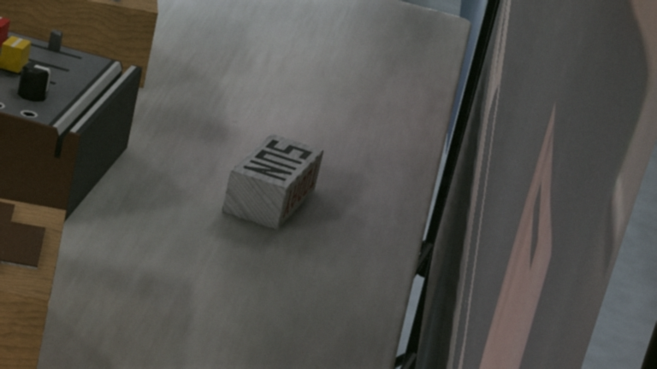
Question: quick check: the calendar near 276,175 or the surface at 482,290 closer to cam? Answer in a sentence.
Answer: Between the calendar near 276,175 and the surface at 482,290, the one closer to the camera is the surface at 482,290.

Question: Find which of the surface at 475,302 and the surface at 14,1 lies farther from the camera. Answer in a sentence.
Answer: Of the pair the surface at 475,302 and the surface at 14,1, the one farther out is the surface at 14,1.

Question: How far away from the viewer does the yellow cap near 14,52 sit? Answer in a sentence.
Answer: The camera's distance to the yellow cap near 14,52 comes out to 169 cm.

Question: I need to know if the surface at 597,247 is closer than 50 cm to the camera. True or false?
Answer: false

